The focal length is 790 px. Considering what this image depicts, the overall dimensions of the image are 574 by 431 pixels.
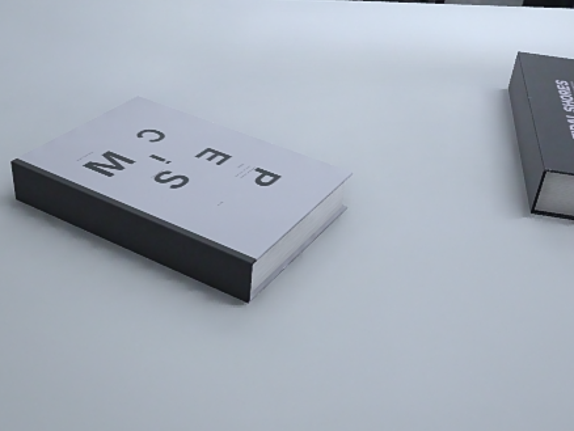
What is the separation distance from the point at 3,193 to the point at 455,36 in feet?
2.05

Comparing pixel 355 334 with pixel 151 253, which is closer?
pixel 355 334

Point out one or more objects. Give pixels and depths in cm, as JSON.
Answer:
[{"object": "white lettered book", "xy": [159, 193], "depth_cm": 58.2}]

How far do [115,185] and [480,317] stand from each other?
279mm

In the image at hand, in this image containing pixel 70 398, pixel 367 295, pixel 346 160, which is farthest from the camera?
pixel 346 160

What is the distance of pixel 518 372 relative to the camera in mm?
505

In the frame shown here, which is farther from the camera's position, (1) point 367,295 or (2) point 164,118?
(2) point 164,118

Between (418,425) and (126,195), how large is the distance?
264 millimetres

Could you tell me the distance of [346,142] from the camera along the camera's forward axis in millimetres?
752

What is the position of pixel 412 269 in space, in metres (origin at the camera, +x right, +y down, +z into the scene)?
(0.093, 0.040, 0.590)

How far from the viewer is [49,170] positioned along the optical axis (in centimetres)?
59.5

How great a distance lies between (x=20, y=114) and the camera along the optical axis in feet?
2.43

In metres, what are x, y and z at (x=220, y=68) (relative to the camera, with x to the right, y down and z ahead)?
(-0.072, -0.159, 0.870)

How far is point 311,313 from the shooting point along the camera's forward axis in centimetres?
53.7

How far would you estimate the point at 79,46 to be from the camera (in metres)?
0.89

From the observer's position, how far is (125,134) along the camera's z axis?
0.65 m

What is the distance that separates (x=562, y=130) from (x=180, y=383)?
1.410 ft

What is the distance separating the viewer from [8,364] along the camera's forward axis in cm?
47.2
